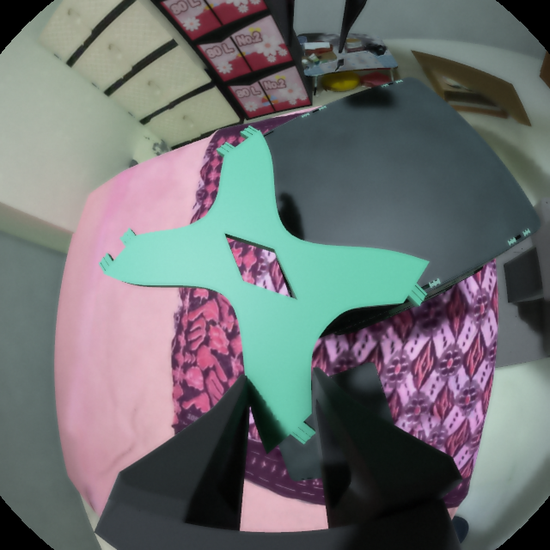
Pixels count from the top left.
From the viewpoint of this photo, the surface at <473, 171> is 139 mm away.
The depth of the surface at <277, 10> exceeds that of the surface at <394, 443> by 84 mm.
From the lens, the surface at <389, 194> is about 164 mm away.
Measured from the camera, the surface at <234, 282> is 111 mm away.
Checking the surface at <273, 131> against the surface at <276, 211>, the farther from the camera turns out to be the surface at <273, 131>.
